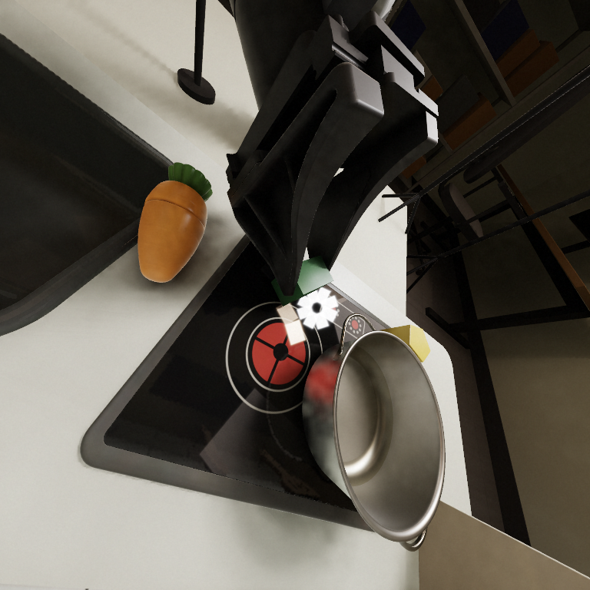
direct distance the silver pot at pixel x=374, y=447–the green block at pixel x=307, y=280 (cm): 17.0
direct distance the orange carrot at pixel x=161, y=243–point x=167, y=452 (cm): 12.2
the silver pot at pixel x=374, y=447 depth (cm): 16.7
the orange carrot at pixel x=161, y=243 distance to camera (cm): 10.9
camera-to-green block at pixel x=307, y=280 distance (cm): 14.4
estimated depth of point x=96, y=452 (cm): 8.8
